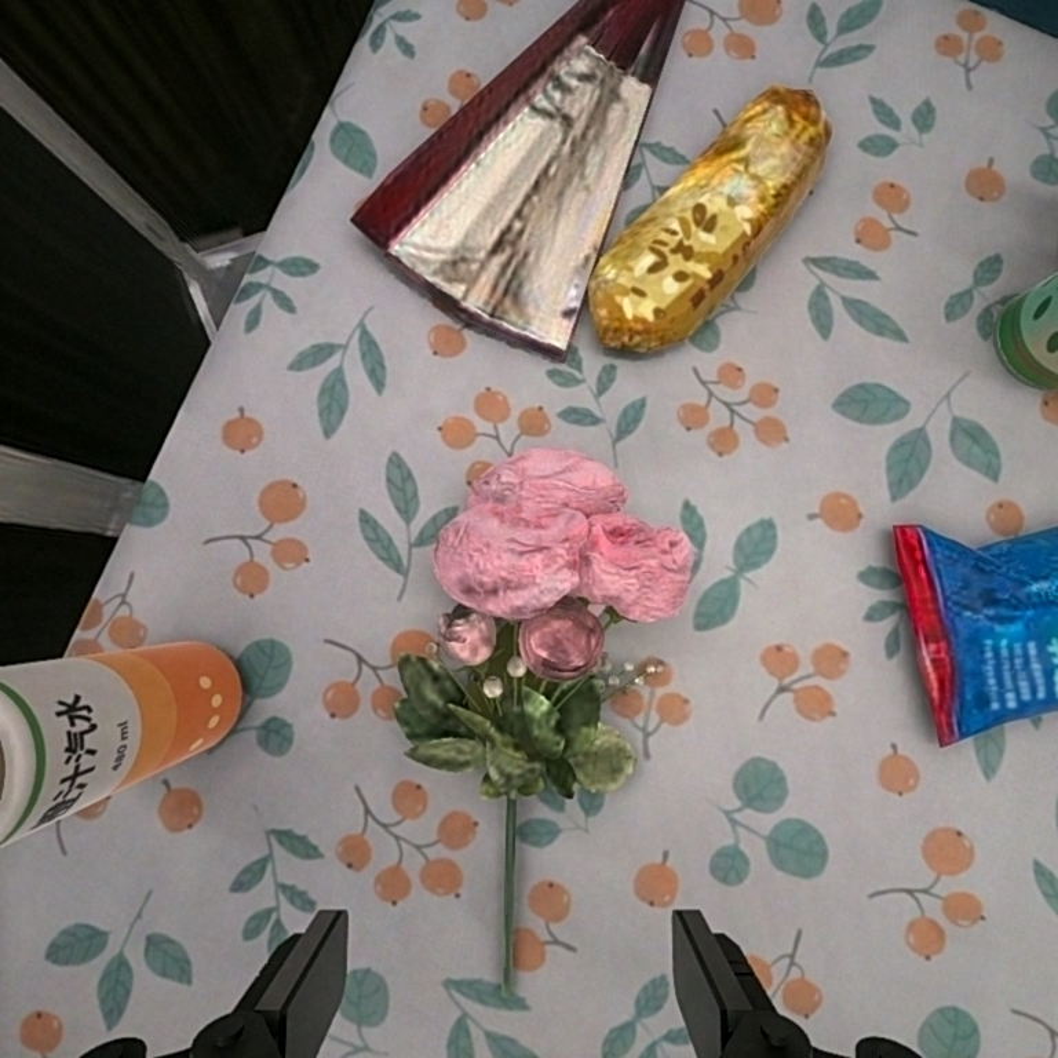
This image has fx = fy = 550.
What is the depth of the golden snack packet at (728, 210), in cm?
35.0
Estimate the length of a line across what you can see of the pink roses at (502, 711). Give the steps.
True size ≈ 13.8 cm
Edges: (400, 678), (636, 755)
Size in the image = √((636 − 400)² + (755 − 678)²) = 248 px
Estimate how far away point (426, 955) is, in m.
0.313
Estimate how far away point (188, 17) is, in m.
0.704
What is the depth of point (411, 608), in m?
0.333
